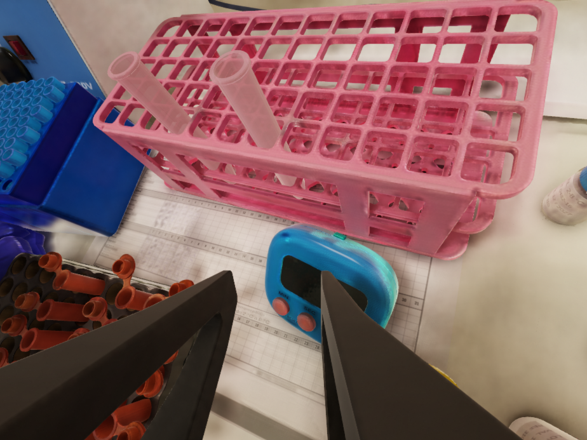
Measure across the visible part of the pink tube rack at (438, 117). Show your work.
Real span ~ 23.0 cm
Edges: (100, 130), (540, 130)
Span in pixels = 540 - 100 = 440 px
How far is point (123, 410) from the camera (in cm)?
11.8
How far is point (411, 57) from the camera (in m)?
0.149
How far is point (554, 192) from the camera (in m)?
0.130
